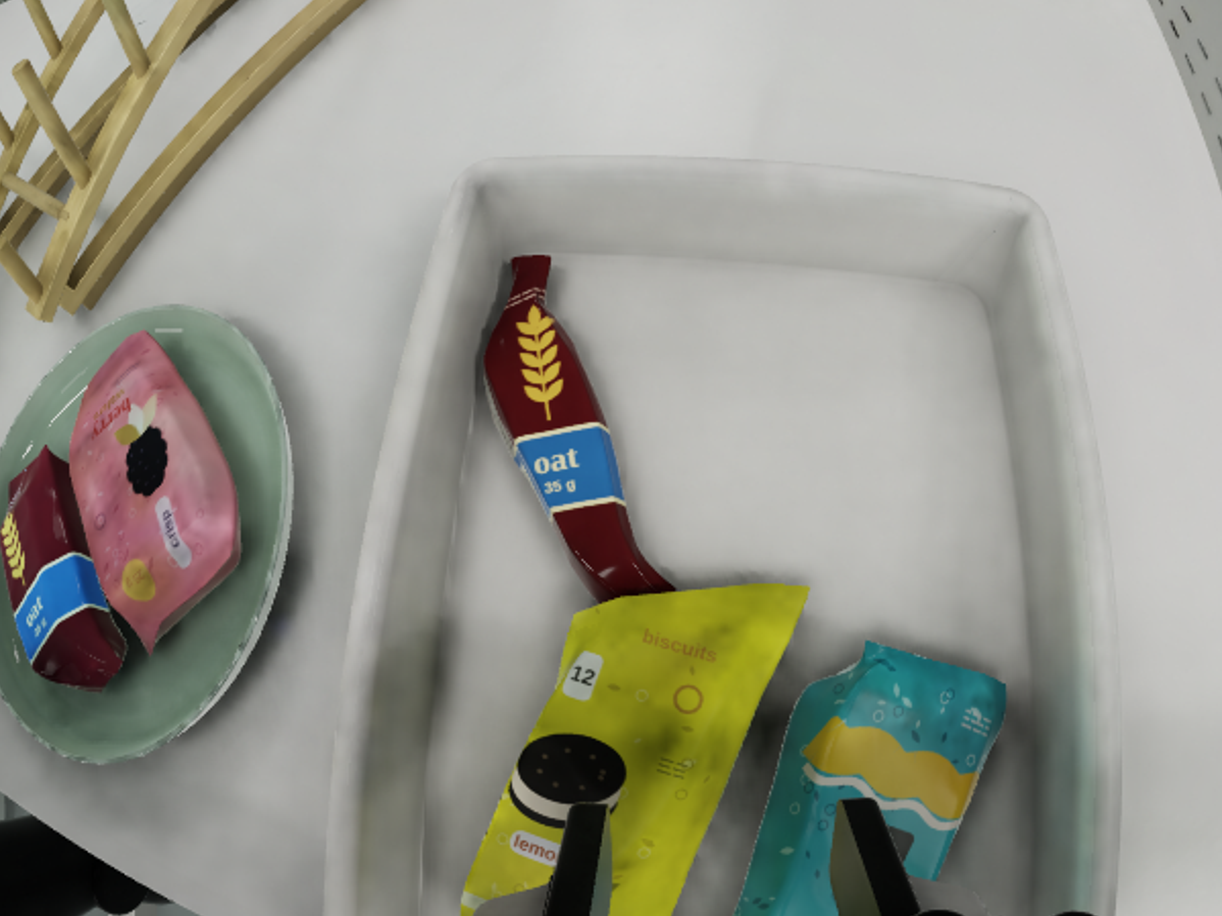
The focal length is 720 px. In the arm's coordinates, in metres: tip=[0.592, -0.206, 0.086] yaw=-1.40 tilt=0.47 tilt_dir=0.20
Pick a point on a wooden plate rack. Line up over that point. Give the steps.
Wooden plate rack: pixel (113, 249)
Going straight down, the gripper lands at: (715, 802)
Error right in the picture ≈ -0.281 m
Error up in the picture ≈ 0.213 m
Picture right, in the arm's axes = (cos(yaw), sin(yaw)) = (cos(-1.40), sin(-1.40)) = (0.170, -0.985)
Picture up, in the arm's axes = (-sin(yaw), cos(yaw)) = (0.985, 0.170)
Move = error right × picture right + error up × picture up = -0.281 × (0.170, -0.985) + 0.213 × (0.985, 0.170) = (0.162, 0.313) m
Goal = tip + move = (0.592, -0.206) + (0.162, 0.313) = (0.754, 0.107) m
Distance to move = √(0.162² + 0.313²) = 0.352 m
Lined up to begin with (within 0.02 m)? 0.352 ≥ 0.02, so no
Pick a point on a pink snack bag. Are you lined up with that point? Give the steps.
Pink snack bag: pixel (121, 455)
Going straight down, the gripper lands at: (715, 802)
Error right in the picture ≈ -0.213 m
Error up in the picture ≈ 0.101 m
Picture right, in the arm's axes = (cos(yaw), sin(yaw)) = (cos(-1.40), sin(-1.40)) = (0.170, -0.985)
Picture up, in the arm's axes = (-sin(yaw), cos(yaw)) = (0.985, 0.170)
Move = error right × picture right + error up × picture up = -0.213 × (0.170, -0.985) + 0.101 × (0.985, 0.170) = (0.063, 0.227) m
Goal = tip + move = (0.592, -0.206) + (0.063, 0.227) = (0.655, 0.021) m
Distance to move = √(0.063² + 0.227²) = 0.236 m
Lined up (within 0.02 m)? 0.236 ≥ 0.02, so no
